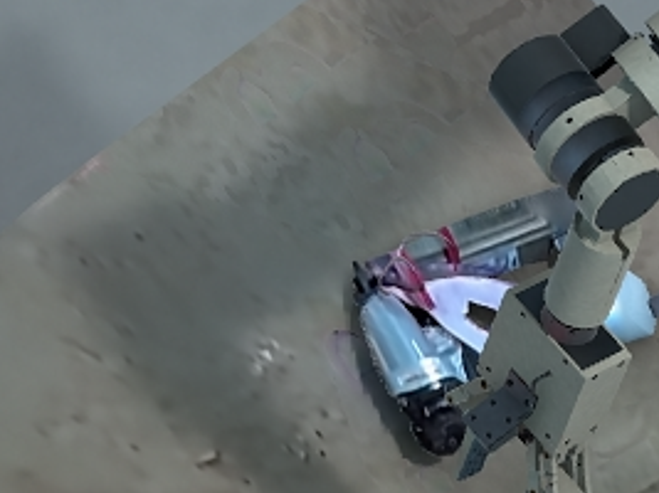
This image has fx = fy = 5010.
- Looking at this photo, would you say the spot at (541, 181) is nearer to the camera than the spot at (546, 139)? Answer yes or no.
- no
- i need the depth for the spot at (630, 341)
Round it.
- 12 feet
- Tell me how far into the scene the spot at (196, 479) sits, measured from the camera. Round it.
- 11 feet
